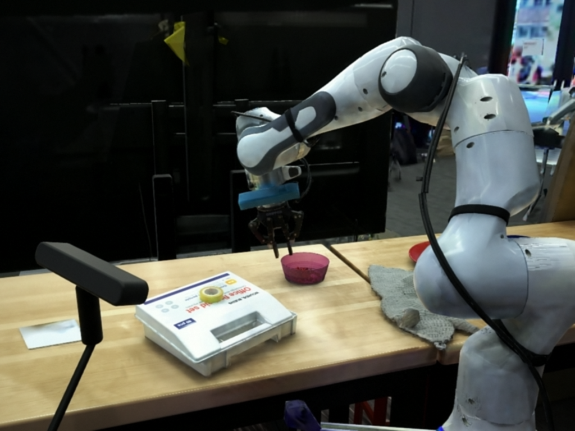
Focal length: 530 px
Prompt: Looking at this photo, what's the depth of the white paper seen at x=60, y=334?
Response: Approx. 40.8 inches

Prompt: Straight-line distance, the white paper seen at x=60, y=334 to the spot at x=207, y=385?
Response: Approx. 13.6 inches

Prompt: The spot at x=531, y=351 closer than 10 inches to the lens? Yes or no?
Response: No

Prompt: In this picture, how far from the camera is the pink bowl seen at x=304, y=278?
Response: Approx. 49.6 inches

